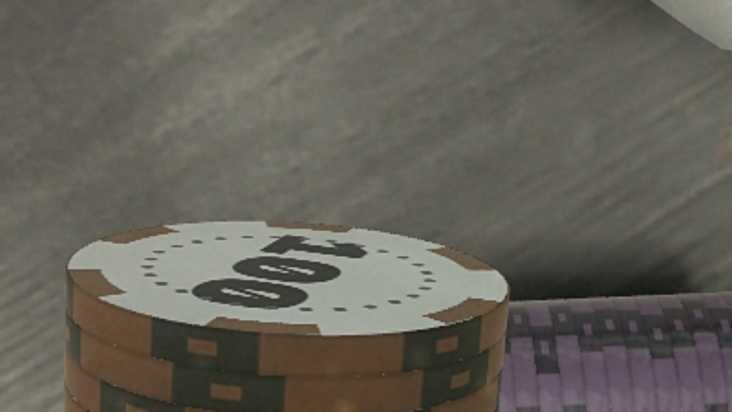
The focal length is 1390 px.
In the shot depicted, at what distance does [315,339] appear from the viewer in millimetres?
105

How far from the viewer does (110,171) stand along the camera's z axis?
0.765ft

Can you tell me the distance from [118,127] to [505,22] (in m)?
0.066

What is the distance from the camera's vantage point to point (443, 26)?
0.753 ft

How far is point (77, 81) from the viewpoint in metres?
0.231

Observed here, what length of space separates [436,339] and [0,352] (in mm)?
146

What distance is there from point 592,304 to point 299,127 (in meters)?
0.057

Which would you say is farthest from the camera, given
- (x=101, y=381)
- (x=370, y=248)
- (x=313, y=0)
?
(x=313, y=0)

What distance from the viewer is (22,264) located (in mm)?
235

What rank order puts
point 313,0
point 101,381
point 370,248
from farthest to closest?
point 313,0 > point 370,248 > point 101,381

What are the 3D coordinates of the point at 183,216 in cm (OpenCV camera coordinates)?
(-3.1, 0.2, 23.4)

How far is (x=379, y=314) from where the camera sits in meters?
0.112

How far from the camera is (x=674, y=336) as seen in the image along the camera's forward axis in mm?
204

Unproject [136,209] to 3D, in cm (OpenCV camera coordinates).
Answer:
(-3.9, 0.1, 23.4)

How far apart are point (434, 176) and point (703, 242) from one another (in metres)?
0.046

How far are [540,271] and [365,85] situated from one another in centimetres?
4.3

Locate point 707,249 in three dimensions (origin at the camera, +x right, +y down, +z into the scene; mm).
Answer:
(57, 7, 234)

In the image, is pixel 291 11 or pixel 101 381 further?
pixel 291 11

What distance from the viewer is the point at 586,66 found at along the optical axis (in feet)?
0.755

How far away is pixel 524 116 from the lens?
0.759ft

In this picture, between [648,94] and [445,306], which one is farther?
[648,94]

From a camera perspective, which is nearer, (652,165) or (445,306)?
(445,306)
